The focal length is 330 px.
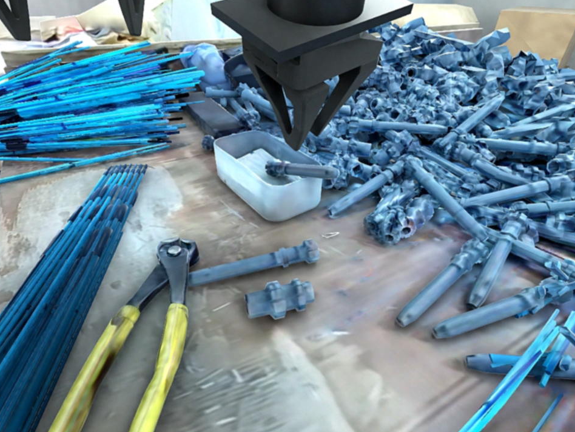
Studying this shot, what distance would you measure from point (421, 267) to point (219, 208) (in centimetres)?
18.3

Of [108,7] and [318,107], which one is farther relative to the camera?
[108,7]

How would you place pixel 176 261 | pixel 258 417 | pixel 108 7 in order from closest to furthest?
pixel 258 417 → pixel 176 261 → pixel 108 7

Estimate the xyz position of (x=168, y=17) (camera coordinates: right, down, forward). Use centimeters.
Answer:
(-61.6, -102.7, 176.6)

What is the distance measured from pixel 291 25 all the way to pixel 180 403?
20.5 centimetres

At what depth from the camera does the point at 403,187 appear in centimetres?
30.8

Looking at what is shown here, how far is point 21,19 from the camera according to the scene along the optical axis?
0.903 ft

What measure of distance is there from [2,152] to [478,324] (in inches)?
19.74

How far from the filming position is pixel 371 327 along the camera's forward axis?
0.681ft

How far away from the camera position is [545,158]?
1.110 ft

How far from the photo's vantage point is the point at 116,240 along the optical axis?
270 mm

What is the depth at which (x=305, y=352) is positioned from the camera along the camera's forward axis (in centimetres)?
19.3

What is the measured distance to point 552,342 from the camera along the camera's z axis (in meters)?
0.199

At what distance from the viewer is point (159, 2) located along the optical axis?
1.636m

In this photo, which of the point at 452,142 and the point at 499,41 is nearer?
the point at 452,142

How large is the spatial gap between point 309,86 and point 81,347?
201 mm

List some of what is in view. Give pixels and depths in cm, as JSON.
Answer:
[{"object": "yellow handled end cutting pliers", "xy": [173, 253], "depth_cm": 23.9}, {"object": "blue-grey plastic hub", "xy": [303, 294], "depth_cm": 20.6}, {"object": "blue-grey stem", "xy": [306, 170], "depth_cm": 27.5}]

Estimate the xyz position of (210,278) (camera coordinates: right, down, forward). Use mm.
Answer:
(-54, 43, 232)
